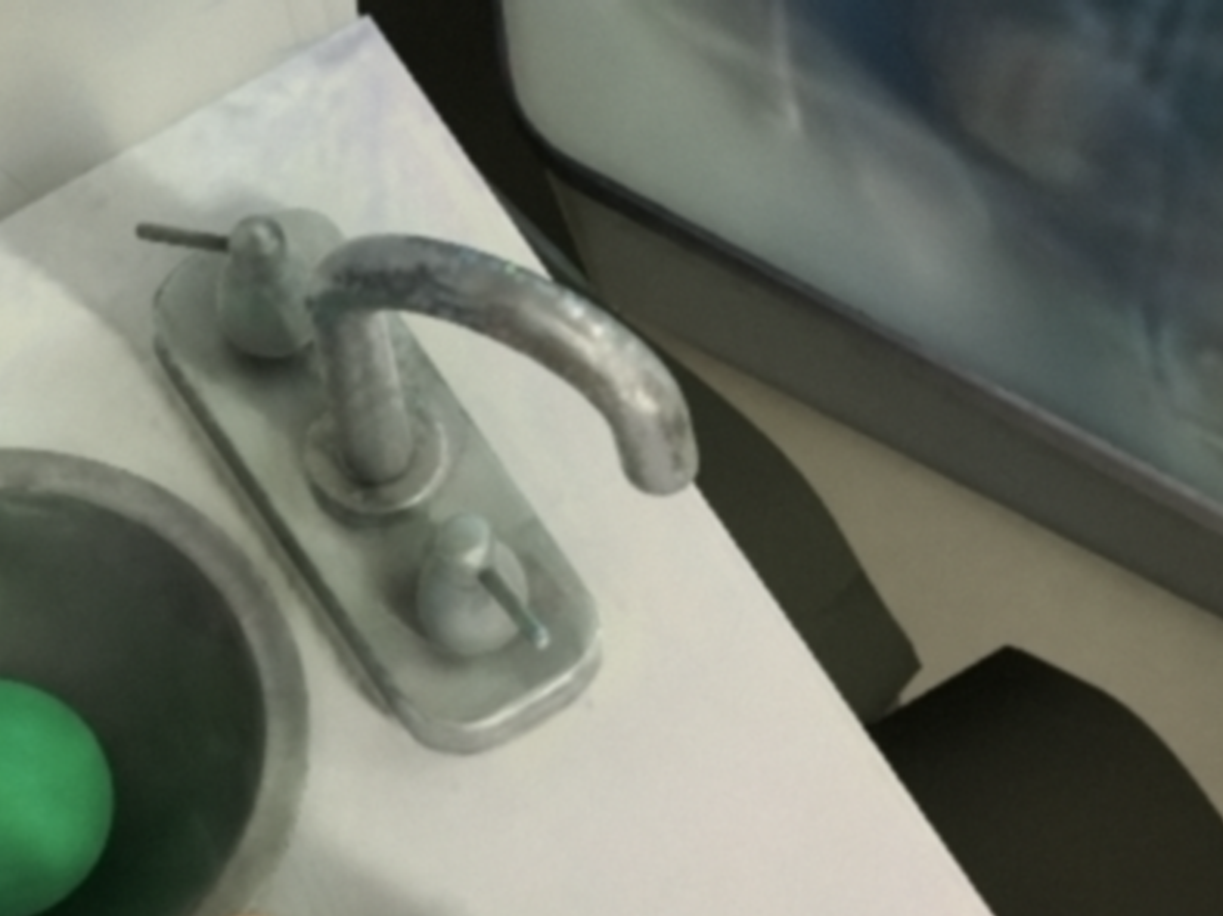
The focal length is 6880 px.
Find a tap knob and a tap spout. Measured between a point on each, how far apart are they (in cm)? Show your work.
Tap knob: pixel (454, 591), depth ≈ 172.1 cm
Tap spout: pixel (647, 436), depth ≈ 165.2 cm
Offset in the image plane ≈ 6.1 cm
Depth offset = 172.1 − 165.2 = 6.9 cm
Straight-line distance = √(offset in the image plane² + depth offset²) = √(6.1² + 6.9²) = 9.2 cm
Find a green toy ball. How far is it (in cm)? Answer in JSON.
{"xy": [26, 811], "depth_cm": 175.6}
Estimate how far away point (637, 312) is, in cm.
275.2
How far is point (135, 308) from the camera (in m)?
1.809
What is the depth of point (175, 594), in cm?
179.6
